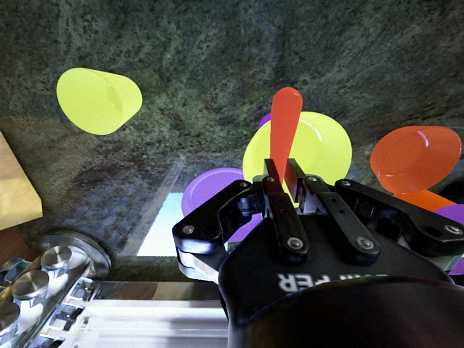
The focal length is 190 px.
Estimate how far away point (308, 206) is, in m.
0.12
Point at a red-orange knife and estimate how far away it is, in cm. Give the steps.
Location: (285, 102)
Edges: (270, 133), (294, 138)
Size in pixels = sqrt((294 - 270)^2 + (138 - 133)^2) = 25 px
Actual size: about 2.0 cm
Distance from the camera = focal length * actual size / size in pixels = 190 * 2.0 / 25 = 15.2 cm
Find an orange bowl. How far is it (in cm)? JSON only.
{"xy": [406, 173], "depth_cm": 36.1}
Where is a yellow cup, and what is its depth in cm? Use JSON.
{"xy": [89, 93], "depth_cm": 27.3}
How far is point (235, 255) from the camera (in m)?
0.08
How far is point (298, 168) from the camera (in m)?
0.15
